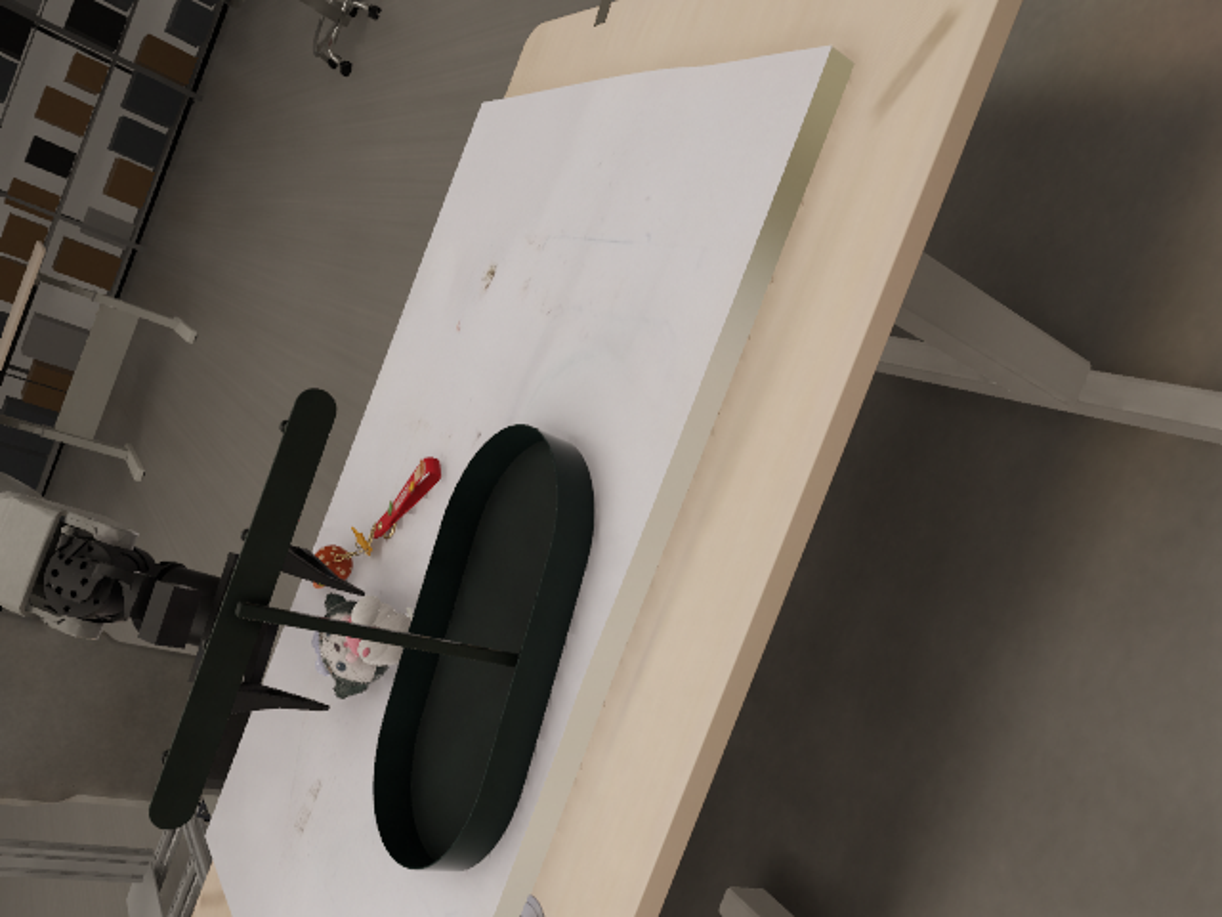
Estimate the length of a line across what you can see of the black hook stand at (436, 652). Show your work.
Physical size ≈ 19.8 cm
Endpoints: (225, 592), (551, 686)
Size in the image = √((551 − 225)² + (686 − 592)²) = 339 px
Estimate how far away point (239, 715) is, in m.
1.210
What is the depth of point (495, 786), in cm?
60.5
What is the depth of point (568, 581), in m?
0.625
